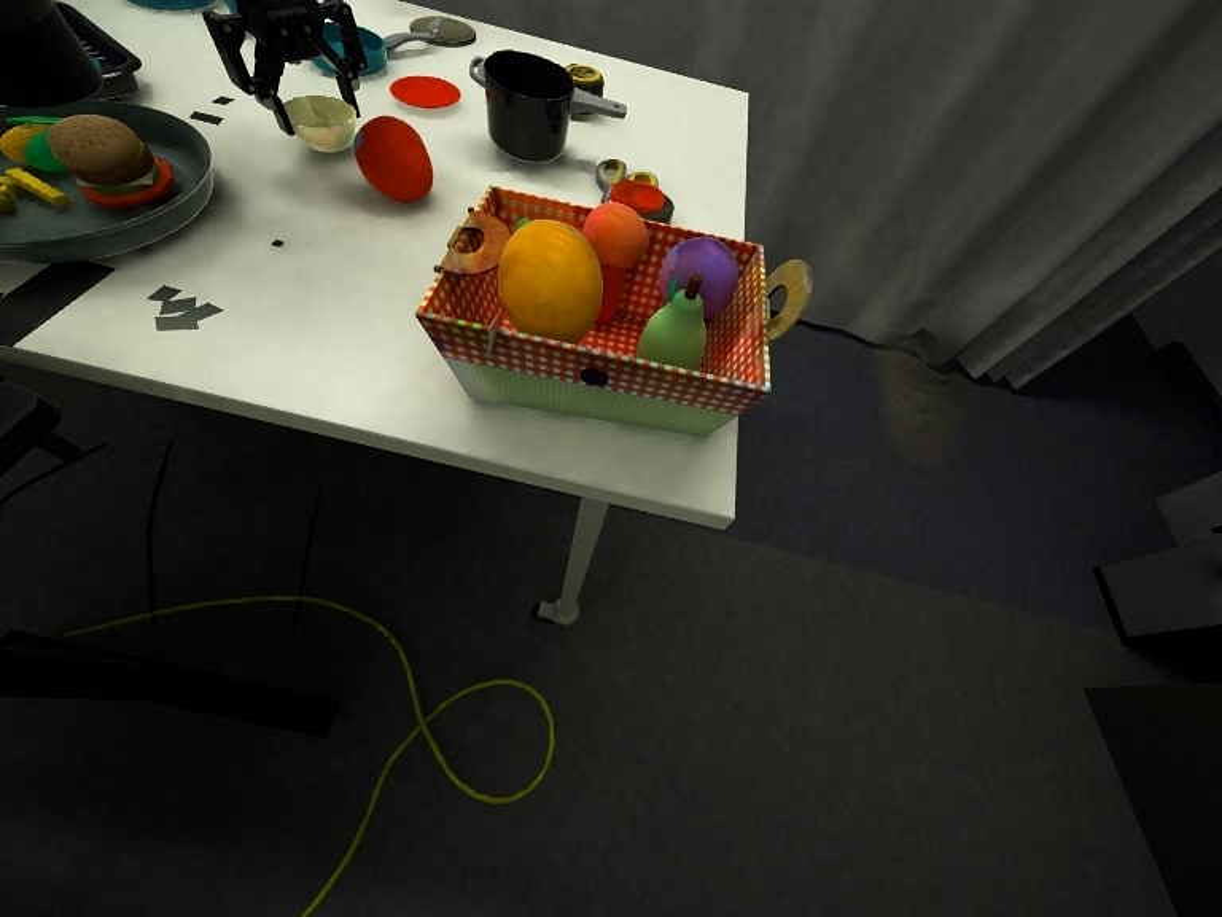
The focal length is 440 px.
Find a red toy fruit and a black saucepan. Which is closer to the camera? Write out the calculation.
Red toy fruit: at (390, 169), depth ≈ 47.8 cm
Black saucepan: at (535, 91), depth ≈ 61.2 cm
Comparison: 47.8 < 61.2
Closer to the camera: red toy fruit
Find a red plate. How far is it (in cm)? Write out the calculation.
Position in the image: (425, 89)
Edge pixels: (391, 92), (461, 92)
Size in the image = 461 - 391 = 70 px
True size ≈ 9.8 cm
Distance from the camera = focal length × true size / size in the image = 440 × 9.8 / 70 = 61.6 cm
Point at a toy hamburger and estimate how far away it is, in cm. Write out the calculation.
Position in the image: (107, 167)
Edge pixels: (81, 192), (133, 134)
Size in the image = √((133 - 81)² + (192 - 134)²) = 78 px
True size ≈ 8.0 cm
Distance from the camera = focal length × true size / size in the image = 440 × 8.0 / 78 = 45.1 cm
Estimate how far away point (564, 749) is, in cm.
92.1
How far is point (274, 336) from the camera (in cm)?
39.9
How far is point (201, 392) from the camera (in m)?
0.36
